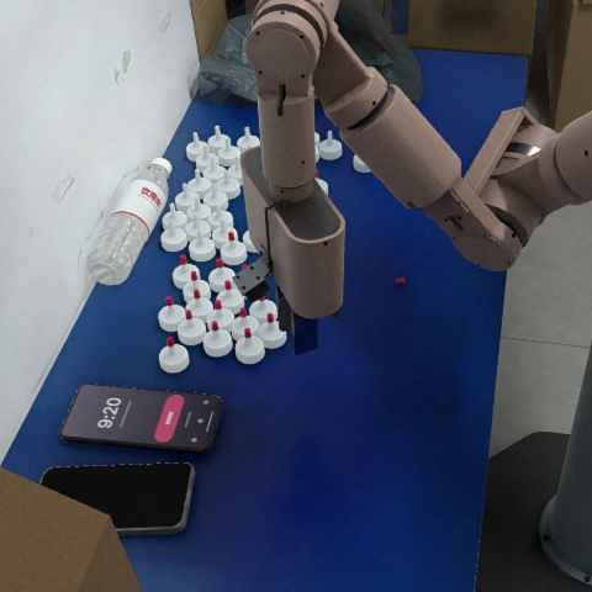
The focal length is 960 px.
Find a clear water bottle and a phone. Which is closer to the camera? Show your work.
Clear water bottle: at (101, 265), depth: about 117.2 cm
Phone: at (119, 407), depth: about 104.6 cm
Comparison: 104.6 < 117.2
Closer to the camera: phone
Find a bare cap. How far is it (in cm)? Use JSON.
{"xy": [197, 246], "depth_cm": 122.7}
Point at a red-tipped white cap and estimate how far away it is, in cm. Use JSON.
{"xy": [255, 344], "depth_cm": 110.1}
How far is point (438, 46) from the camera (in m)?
1.60
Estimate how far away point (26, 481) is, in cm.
52.4
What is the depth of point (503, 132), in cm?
91.7
